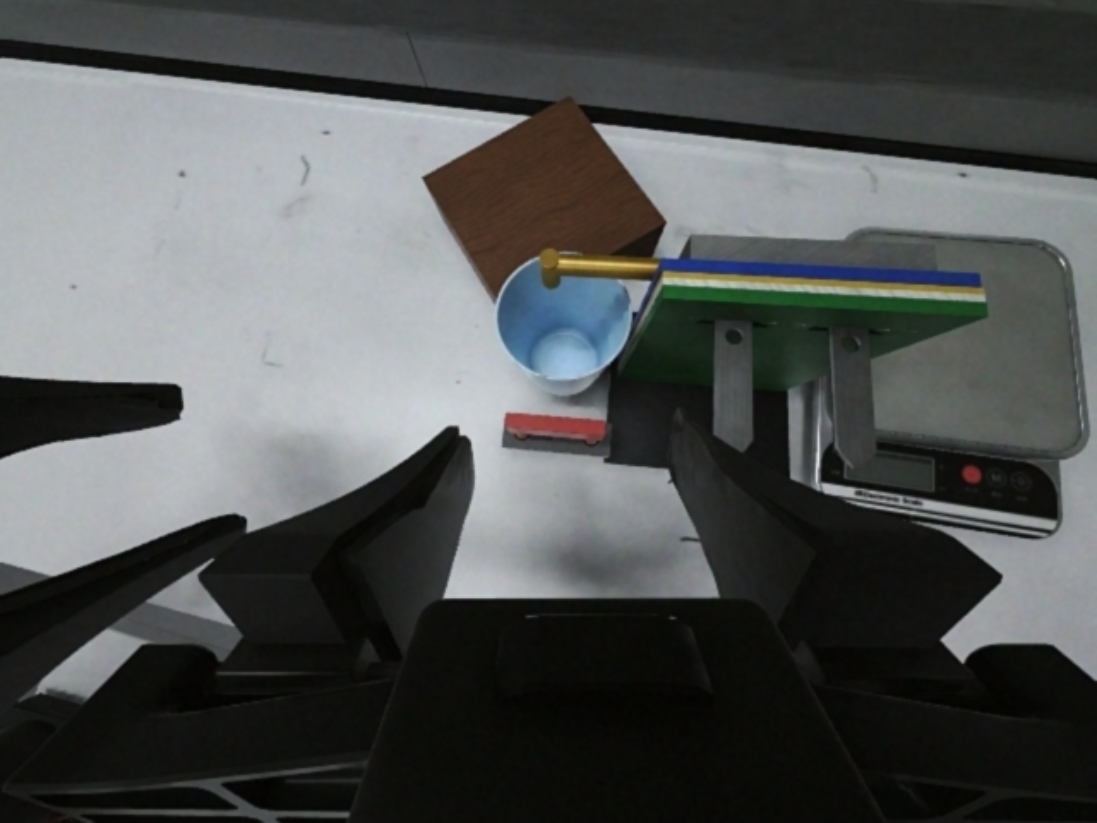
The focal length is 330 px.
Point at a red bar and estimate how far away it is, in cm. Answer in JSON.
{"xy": [540, 422], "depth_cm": 19.0}
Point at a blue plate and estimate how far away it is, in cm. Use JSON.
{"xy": [962, 280], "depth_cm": 12.6}
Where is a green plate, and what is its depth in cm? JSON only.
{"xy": [667, 350], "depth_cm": 18.5}
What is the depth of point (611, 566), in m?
0.234
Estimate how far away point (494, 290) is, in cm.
22.7
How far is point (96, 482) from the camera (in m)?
0.267
